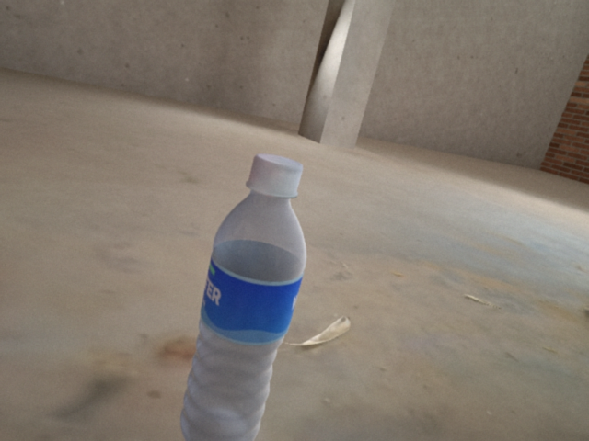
[request] Please report the distance between the lens and the dry pale husk leaf seen at x=331, y=332. Give it in meters. Number only.
[reply] 0.493
[request] Depth estimate for the clear water bottle seen at x=231, y=392, please. Give it in meters. Number only.
[reply] 0.274
[request] Depth to point x=224, y=323, please. Give it in meters. Number only.
[reply] 0.258
